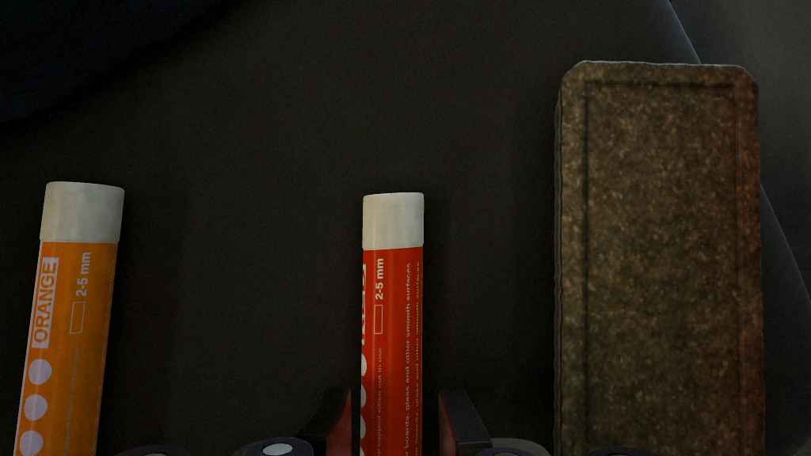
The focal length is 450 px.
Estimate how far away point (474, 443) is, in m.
0.085
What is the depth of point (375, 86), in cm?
14.7
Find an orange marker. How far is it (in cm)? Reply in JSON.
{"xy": [68, 366], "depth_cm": 11.6}
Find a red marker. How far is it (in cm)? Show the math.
Pixel: (401, 379)
Opposite edges: (362, 323), (422, 324)
Size in the image = sqrt((422 - 362)^2 + (324 - 323)^2) = 60 px
Real size: about 1.8 cm
Distance from the camera = focal length * real size / size in the image = 450 * 1.8 / 60 = 13.5 cm
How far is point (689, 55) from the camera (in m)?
0.153
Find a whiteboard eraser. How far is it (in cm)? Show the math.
Pixel: (691, 349)
Opposite edges: (554, 258), (761, 258)
Size in the image = 761 - 554 = 207 px
Real size: about 5.3 cm
Distance from the camera = focal length * real size / size in the image = 450 * 5.3 / 207 = 11.5 cm
